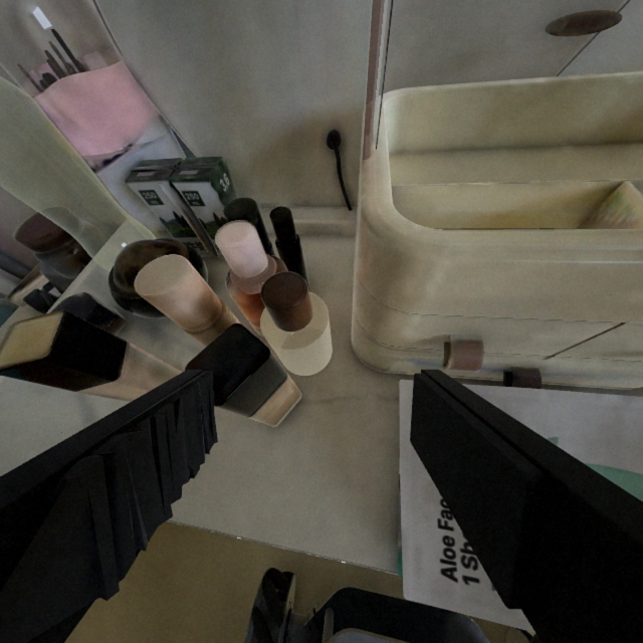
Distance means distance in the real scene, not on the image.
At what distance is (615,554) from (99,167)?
1.296 ft

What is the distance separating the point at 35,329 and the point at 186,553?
3.272 ft

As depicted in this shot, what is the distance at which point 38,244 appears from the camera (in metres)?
0.36

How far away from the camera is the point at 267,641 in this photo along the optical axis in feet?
1.64

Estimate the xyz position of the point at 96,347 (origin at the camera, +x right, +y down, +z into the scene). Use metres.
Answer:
(-0.133, 0.015, 0.135)

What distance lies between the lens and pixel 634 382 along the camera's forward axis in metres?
0.17

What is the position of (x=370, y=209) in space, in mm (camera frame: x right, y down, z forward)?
(23, -52, 105)

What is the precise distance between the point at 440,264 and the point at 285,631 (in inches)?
35.28

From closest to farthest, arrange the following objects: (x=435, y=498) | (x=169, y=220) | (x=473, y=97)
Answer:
(x=435, y=498), (x=473, y=97), (x=169, y=220)

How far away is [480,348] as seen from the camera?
133 mm

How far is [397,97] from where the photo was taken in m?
0.17

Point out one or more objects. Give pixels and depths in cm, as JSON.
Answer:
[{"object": "cosmetic bottle", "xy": [309, 359], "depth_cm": 18.2}]

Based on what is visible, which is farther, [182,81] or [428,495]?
[182,81]

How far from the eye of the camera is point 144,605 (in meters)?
0.68

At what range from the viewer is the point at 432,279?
0.322ft

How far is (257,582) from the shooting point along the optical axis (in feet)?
2.24

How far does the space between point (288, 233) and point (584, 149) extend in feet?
0.79
